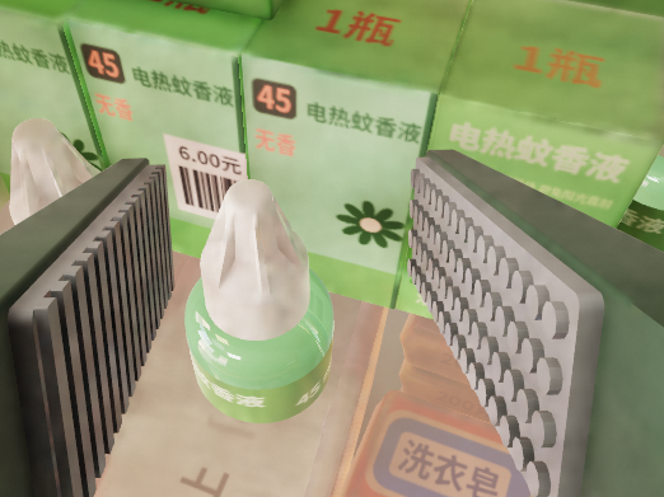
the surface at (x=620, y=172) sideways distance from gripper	Right: 7.2 centimeters
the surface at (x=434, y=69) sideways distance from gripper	Right: 3.3 centimeters
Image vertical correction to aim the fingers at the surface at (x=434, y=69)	Up
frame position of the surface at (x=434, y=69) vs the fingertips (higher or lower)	Higher
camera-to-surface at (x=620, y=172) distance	15.4 centimeters
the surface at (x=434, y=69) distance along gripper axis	4.8 centimeters
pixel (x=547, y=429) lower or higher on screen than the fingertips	Lower
